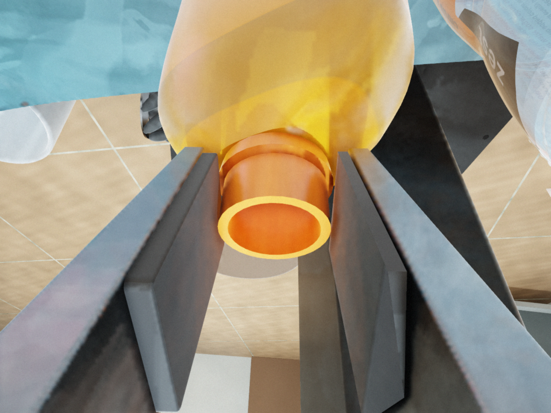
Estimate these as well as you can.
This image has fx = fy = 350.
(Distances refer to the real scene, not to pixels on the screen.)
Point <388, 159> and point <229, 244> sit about 11.0 inches from each other.
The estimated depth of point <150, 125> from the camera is 27.8 inches.
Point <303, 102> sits 2.8 inches from the camera.
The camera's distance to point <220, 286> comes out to 67.3 inches.
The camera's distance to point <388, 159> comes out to 12.7 inches.
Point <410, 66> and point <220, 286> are 67.2 inches apart.
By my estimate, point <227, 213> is 2.6 inches from the camera.
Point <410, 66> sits 3.4 inches from the camera.
